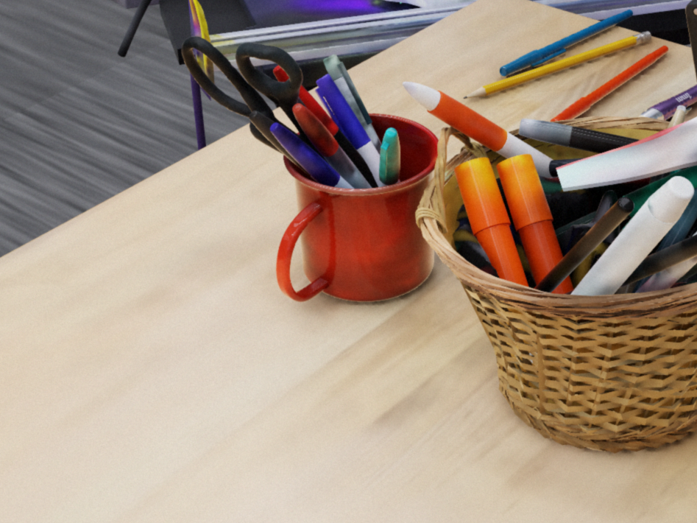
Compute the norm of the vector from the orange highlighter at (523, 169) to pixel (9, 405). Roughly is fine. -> 30 cm
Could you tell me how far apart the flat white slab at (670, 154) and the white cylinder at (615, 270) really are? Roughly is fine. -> 8 cm
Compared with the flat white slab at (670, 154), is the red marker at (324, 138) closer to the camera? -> no
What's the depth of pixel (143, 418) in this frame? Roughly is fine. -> 71 cm
